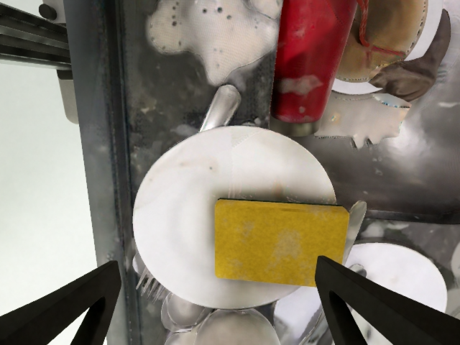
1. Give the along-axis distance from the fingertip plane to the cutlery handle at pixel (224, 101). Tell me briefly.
Approximately 11.7 cm.
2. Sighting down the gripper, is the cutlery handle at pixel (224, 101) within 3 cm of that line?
nope
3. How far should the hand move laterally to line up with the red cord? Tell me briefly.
Best guess: 17.0 cm to the right.
